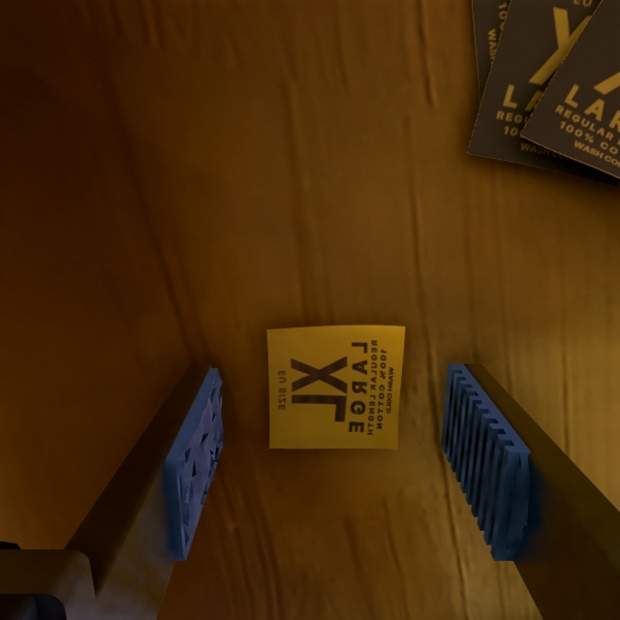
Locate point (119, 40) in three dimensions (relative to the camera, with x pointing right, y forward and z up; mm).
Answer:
(-45, 115, 64)

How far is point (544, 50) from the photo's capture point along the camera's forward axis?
0.11 meters

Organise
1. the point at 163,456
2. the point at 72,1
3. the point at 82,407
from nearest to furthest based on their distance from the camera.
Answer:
the point at 163,456 < the point at 72,1 < the point at 82,407

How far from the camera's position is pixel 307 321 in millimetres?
135

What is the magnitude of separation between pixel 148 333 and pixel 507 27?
0.12 m

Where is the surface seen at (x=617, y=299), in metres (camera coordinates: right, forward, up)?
(0.085, 0.133, 0.003)

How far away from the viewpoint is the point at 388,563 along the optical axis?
159mm

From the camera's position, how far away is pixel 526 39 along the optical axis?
0.11 m

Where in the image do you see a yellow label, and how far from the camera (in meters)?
(309, 384), 0.139 meters

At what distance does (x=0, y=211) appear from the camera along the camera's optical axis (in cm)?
12.7

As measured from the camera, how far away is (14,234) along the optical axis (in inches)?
5.05

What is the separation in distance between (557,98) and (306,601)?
16.7 cm

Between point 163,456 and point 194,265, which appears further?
point 194,265

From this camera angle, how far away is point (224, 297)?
0.437 ft

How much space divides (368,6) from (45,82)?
0.262ft

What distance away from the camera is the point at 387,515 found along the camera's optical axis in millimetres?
154

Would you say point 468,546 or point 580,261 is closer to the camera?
point 580,261

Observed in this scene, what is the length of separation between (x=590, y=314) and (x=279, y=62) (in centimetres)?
10.6
